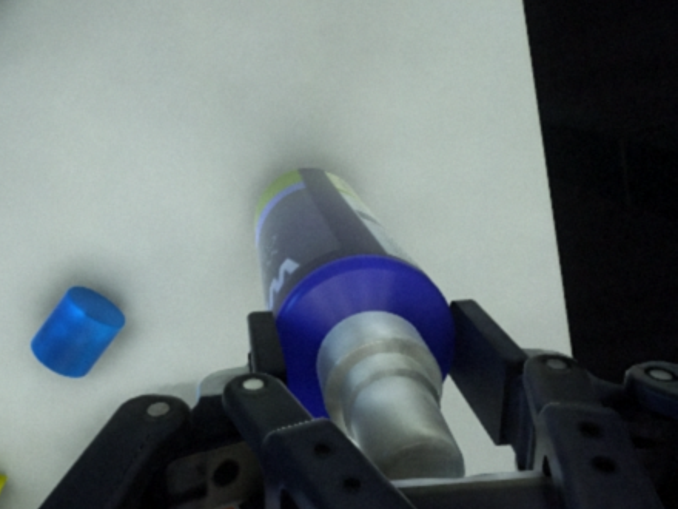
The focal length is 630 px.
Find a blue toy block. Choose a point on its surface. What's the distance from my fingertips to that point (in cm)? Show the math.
Where the fingertips would meet: pixel (359, 332), depth ≈ 17.4 cm
Blue toy block: pixel (93, 332), depth ≈ 28.7 cm
Ahead = object depth − fingertip depth = 28.7 − 17.4 = 11.3 cm
Right of the fingertips ≈ -10.8 cm
Down from the fingertips ≈ 1.6 cm
Distance = √(ahead² + right² + down²) = √(11.3² + (-10.8)² + 1.6²) = 15.7 cm
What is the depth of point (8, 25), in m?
0.27
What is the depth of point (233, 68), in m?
0.29
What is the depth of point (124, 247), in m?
0.31
